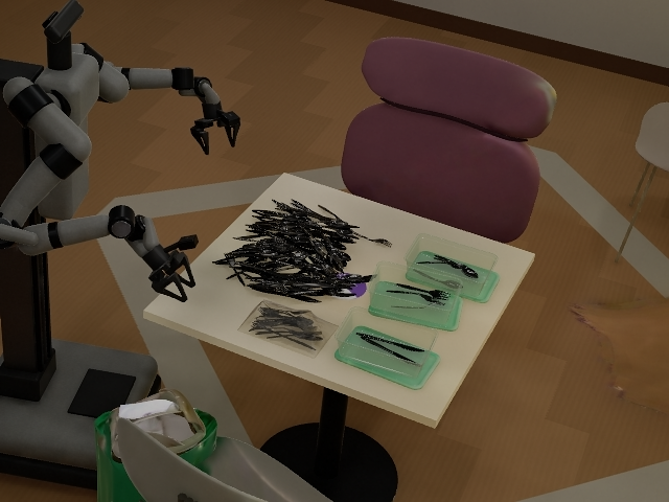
### Find the distance between the purple chair at pixel <390, 157> and the camera.
About 3.99 m.

### What's the camera's distance to the clear tray at pixel <425, 253>?
About 3.41 m.

### What's the as-the-crow-flies distance from the purple chair at pixel <390, 157> to the surface at <451, 202>?
About 0.25 m.

### Let me know the depth of the surface at <475, 141>.
About 3.90 m.

### Between the surface at <381, 188> and the surface at <49, 71>, what's closest to the camera?
The surface at <49, 71>.

